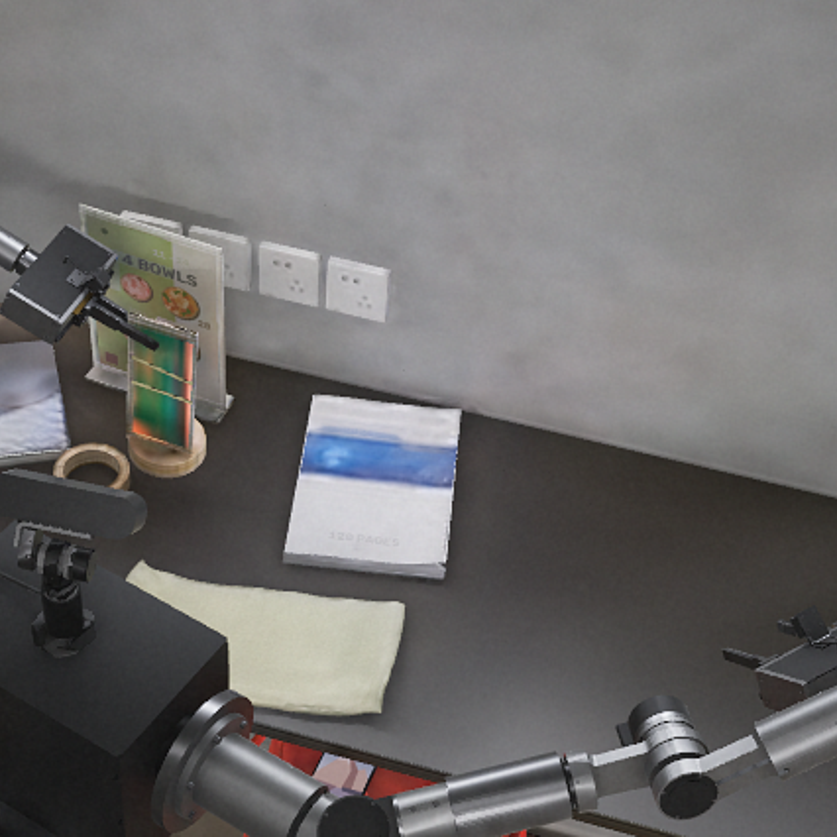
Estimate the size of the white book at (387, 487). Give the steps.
True size ≈ 21.4 cm
Endpoints: (296, 478), (451, 494)
Apparent size = √((451 - 296)² + (494 - 478)²) = 156 px
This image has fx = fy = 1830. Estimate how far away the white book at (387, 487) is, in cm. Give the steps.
Depth = focal length · true size / apparent size = 1830 · 21.4 / 156 = 251.0 cm
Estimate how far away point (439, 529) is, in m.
2.444
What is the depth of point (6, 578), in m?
1.920
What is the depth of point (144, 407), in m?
2.383
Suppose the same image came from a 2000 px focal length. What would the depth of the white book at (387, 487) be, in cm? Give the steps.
Depth = focal length · true size / apparent size = 2000 · 21.4 / 156 = 274.4 cm
